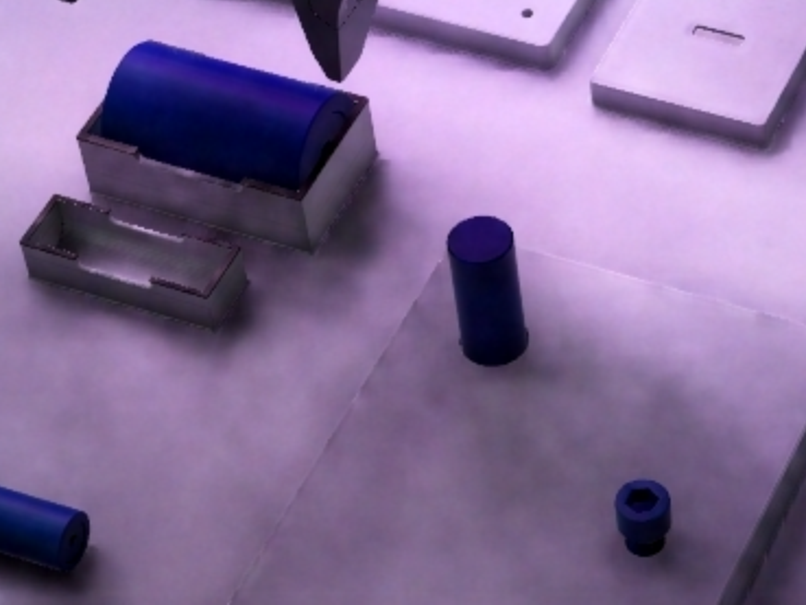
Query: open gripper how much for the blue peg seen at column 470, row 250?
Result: 1.6 cm
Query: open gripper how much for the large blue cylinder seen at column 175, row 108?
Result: 3.0 cm
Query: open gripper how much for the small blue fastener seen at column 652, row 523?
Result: 1.3 cm
